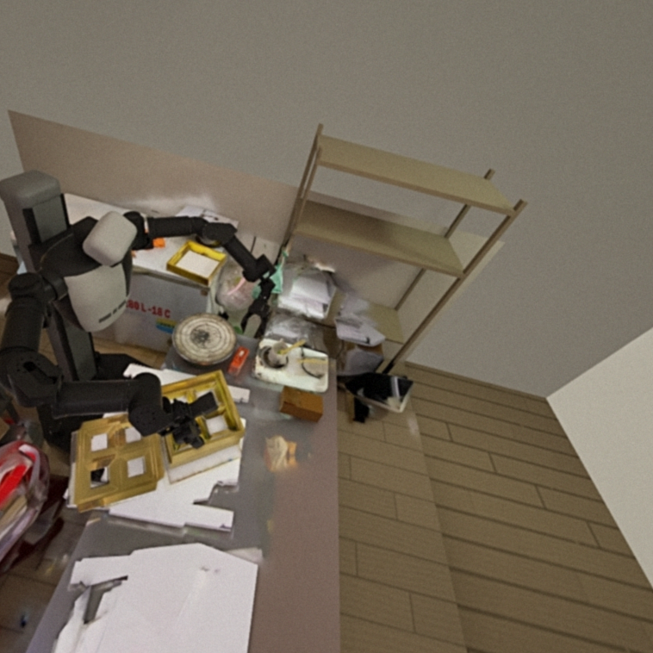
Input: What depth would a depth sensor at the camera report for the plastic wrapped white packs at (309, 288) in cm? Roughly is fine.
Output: 216
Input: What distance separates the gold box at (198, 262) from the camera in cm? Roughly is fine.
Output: 183
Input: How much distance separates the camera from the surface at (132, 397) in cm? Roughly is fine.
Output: 72
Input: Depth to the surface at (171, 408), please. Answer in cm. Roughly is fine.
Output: 80
